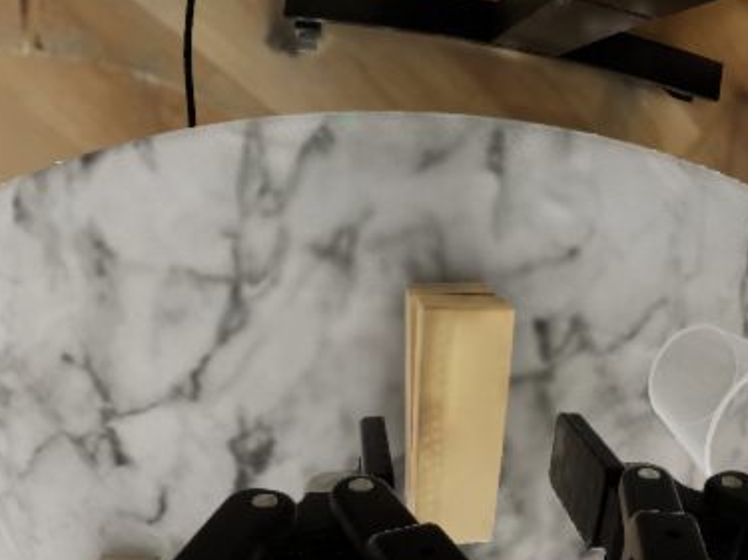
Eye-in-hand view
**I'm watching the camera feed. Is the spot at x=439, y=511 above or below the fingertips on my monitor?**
below

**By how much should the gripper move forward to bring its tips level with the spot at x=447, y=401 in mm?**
5

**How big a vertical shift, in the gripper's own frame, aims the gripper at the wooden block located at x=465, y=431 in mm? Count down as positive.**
-1

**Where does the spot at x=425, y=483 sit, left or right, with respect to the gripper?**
left

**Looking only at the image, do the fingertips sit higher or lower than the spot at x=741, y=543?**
higher

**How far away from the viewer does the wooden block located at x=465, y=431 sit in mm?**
177

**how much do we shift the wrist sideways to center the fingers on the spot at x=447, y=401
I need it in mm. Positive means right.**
-6

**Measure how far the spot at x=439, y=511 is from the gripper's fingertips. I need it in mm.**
27

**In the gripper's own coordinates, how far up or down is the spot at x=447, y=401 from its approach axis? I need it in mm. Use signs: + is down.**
-10

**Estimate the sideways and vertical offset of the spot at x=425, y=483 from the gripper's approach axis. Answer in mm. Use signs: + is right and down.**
-11, 16

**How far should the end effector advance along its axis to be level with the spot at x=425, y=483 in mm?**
6

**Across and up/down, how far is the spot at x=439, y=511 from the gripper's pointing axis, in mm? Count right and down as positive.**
-7, 26

